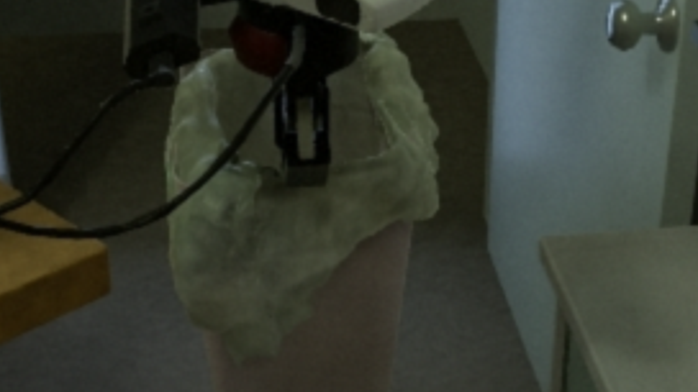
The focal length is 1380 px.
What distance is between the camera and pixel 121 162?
2783 millimetres

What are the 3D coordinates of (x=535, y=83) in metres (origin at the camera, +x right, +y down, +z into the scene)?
(0.272, -0.165, 1.997)

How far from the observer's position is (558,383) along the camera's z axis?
1192mm

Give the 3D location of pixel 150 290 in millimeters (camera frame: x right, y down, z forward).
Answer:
(-335, 161, 2370)

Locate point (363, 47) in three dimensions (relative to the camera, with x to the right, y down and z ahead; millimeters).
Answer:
(11, -112, 1041)

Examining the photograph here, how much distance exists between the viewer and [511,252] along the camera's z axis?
2238 mm

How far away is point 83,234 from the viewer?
720mm

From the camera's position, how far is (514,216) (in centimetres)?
220.1

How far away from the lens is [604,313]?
1.056 m

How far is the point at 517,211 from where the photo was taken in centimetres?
217.8

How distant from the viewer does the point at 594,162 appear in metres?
1.701

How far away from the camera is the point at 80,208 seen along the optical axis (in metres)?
2.621
